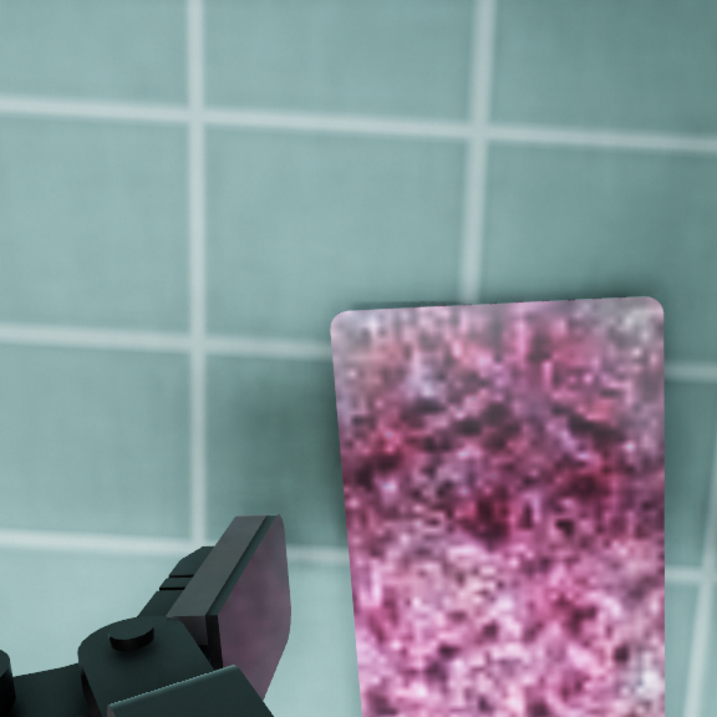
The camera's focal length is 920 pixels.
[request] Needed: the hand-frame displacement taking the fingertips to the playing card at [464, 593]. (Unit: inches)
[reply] 0.3 inches left, 0.5 inches down and 0.5 inches forward to get there.
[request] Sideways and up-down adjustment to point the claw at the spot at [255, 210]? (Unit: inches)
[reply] Adjust 1.7 inches left and 2.2 inches up.
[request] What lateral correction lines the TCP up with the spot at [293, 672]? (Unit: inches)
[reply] Roughly 1.5 inches left.
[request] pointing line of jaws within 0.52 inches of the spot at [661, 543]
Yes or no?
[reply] no
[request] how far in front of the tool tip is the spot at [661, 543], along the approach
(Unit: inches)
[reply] That'd be 0.5 inches.
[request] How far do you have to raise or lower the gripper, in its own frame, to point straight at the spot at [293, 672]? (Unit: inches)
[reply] It's 1.2 inches down.
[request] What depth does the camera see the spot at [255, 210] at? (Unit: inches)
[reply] The depth is 6.2 inches.
